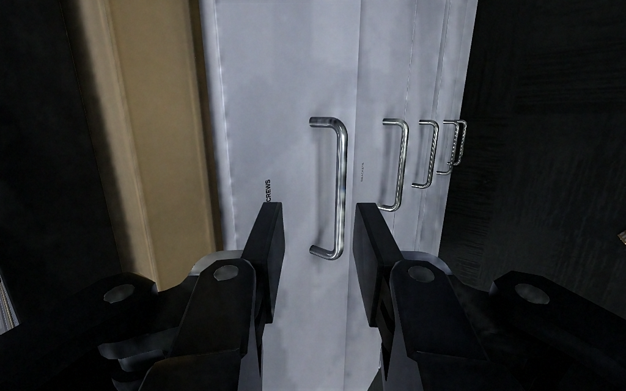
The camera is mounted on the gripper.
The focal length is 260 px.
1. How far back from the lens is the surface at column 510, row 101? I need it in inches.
About 26.9 in
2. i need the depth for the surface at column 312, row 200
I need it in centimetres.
About 20.4 cm
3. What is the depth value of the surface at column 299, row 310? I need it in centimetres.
About 21.6 cm
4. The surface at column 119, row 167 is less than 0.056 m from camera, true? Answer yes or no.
No
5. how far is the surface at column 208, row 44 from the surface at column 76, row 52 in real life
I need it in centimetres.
About 5.9 cm
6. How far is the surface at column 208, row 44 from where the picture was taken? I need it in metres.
About 0.126 m
